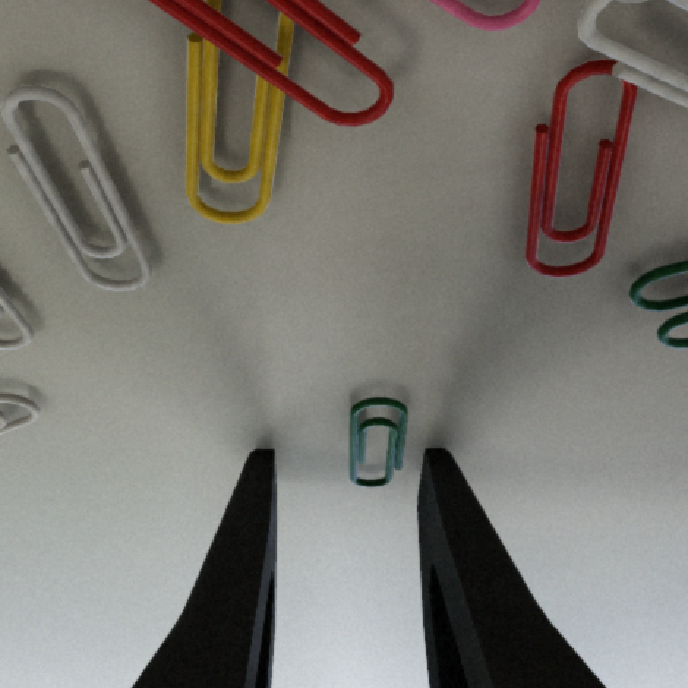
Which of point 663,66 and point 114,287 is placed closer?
point 663,66

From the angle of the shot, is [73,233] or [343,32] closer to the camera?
[343,32]

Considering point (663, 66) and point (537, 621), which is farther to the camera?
point (537, 621)

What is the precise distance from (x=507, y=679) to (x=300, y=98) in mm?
58

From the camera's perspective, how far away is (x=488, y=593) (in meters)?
0.100

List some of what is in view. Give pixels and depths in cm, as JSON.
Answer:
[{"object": "green paper clip", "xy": [360, 455], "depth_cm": 12.6}, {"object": "red paper clip", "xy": [605, 166], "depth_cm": 7.6}, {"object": "yellow paper clip", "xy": [259, 139], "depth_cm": 7.2}]

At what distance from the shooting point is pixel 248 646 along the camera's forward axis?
0.092 metres

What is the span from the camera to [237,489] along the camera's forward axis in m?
0.116

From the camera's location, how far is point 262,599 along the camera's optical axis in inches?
4.12

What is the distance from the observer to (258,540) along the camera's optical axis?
0.350ft

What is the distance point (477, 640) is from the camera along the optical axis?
9.4 centimetres

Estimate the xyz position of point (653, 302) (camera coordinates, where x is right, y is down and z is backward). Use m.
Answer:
(0.032, -0.004, -0.094)

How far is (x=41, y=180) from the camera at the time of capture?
7.6 centimetres

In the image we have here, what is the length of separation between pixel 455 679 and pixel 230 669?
4.0cm

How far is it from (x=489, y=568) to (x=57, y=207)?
0.060m

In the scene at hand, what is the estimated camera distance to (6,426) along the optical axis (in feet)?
0.386

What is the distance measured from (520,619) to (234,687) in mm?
30

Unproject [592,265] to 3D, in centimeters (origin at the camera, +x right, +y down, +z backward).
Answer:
(2.4, -0.8, -8.8)
